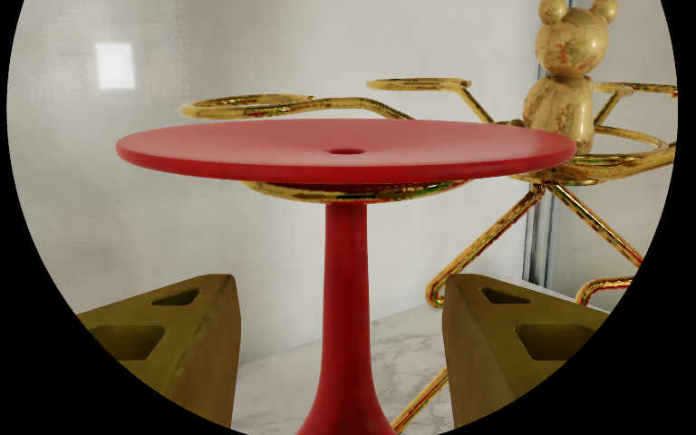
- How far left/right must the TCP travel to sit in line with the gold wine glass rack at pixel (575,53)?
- Right 6.9 centimetres
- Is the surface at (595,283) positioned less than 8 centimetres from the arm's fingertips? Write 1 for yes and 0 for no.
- 0
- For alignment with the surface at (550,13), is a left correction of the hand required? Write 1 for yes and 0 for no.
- 0
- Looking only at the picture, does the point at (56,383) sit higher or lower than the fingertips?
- Lower
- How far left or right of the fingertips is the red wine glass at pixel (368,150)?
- Right 0.4 centimetres
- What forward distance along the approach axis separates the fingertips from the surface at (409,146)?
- ~1.8 centimetres
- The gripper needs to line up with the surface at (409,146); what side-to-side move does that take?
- Right 1.1 centimetres
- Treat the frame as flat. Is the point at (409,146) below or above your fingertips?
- Above
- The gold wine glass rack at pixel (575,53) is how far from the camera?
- ~18.7 centimetres
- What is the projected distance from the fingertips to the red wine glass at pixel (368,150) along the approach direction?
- ~1.6 centimetres
